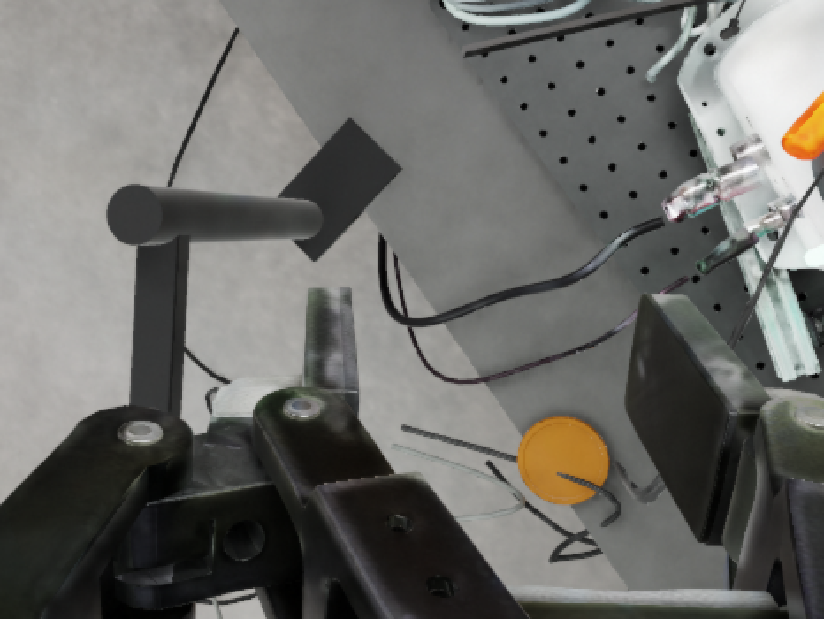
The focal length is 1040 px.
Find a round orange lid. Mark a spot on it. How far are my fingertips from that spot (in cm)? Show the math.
Where the fingertips would meet: pixel (484, 343), depth ≈ 17.1 cm
Round orange lid: pixel (559, 446), depth ≈ 80.3 cm
Forward = object depth − fingertip depth = 80.3 − 17.1 = 63.2 cm
Right of the fingertips ≈ 17.6 cm
Down from the fingertips ≈ 11.7 cm
Total distance = √(forward² + right² + down²) = √(63.2² + 17.6² + 11.7²) = 66.6 cm
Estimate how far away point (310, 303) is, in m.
0.16
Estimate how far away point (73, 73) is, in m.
1.86
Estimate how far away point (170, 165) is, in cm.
181.2
